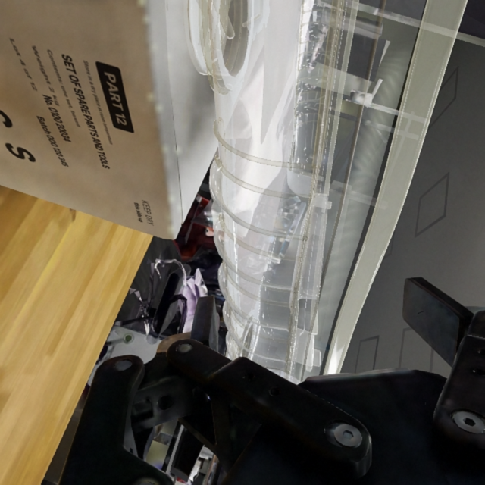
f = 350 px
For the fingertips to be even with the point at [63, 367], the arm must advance 16.9 cm.
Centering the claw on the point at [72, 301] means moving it 19.1 cm to the left and 8.3 cm down.
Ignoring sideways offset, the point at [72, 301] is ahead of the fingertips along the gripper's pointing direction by 16.4 cm.
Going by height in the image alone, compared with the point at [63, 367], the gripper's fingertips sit higher.
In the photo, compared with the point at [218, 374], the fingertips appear higher.
